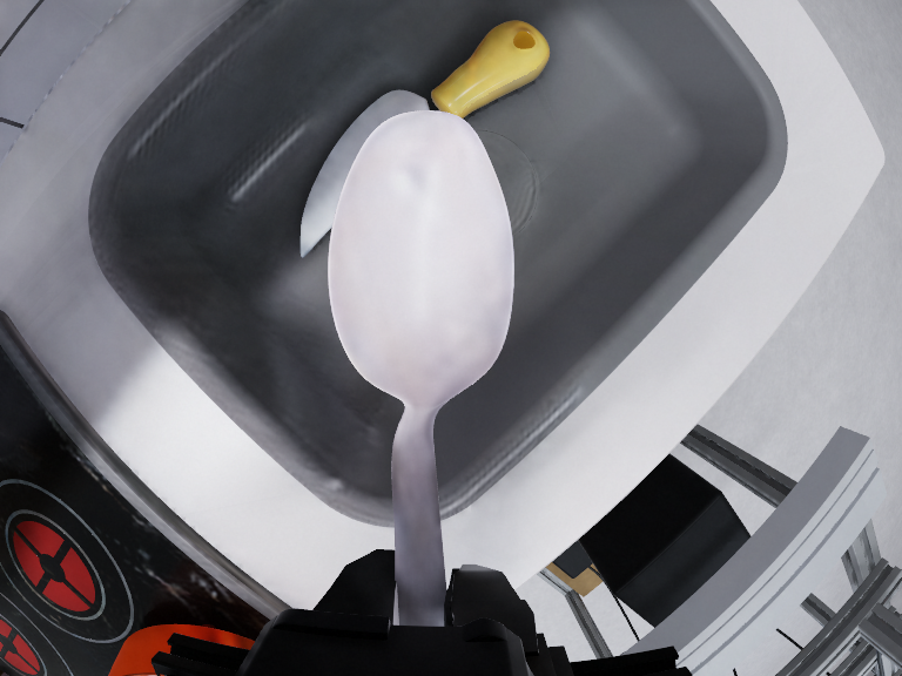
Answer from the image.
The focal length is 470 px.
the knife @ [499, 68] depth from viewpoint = 16.0 centimeters
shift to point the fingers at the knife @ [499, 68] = right by 2.5 centimeters, then up by 16.5 centimeters
